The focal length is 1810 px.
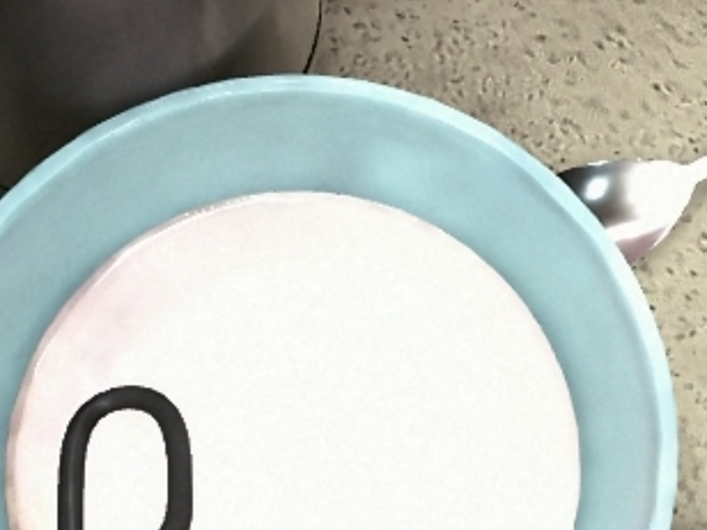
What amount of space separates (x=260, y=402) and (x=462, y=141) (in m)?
0.11

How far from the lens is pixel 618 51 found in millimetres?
653

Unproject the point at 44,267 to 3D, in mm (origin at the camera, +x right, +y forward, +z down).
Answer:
(-92, 557, 1)

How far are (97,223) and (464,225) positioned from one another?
11.4 cm

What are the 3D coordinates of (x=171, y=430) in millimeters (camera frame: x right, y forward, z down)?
(-47, 473, 43)

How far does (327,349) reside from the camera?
595 millimetres

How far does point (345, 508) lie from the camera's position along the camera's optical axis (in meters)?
0.58

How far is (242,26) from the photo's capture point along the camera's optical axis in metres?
0.54

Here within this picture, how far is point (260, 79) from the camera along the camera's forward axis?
0.54 meters

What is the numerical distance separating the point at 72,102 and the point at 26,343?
80 mm

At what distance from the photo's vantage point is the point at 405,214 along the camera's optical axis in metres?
0.58

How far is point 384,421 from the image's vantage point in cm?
59.1

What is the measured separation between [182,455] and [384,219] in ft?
0.47

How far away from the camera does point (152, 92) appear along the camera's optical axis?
0.54m
